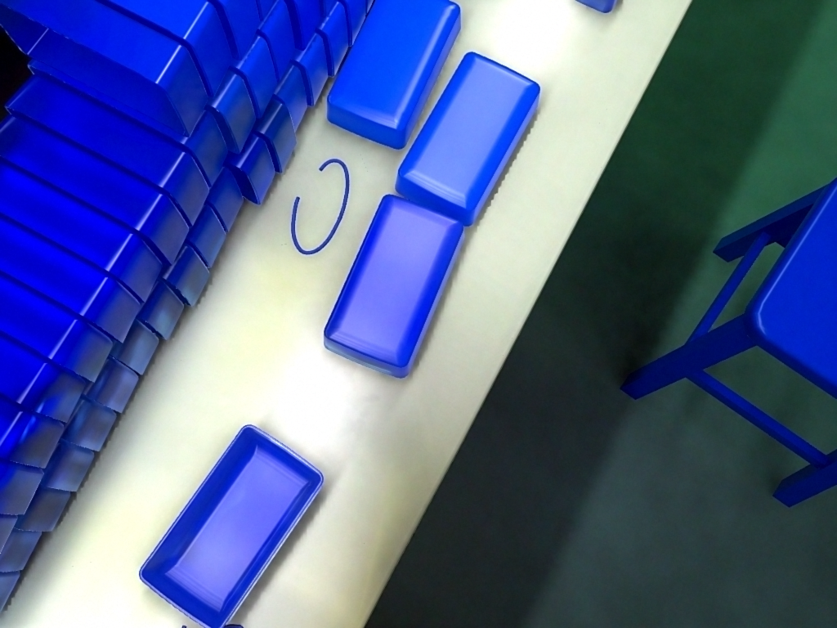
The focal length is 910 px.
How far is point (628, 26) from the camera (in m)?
0.85
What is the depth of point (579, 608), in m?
1.45
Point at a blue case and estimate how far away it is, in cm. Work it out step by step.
Pixel: (268, 500)
Edge pixels: (175, 607), (290, 448)
Size in pixels = √((290 − 175)² + (607 − 448)²) = 196 px
Real size ≈ 14.4 cm
Depth = focal length × real size / size in pixels = 910 × 14.4 / 196 = 66.9 cm
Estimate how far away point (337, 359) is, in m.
0.77
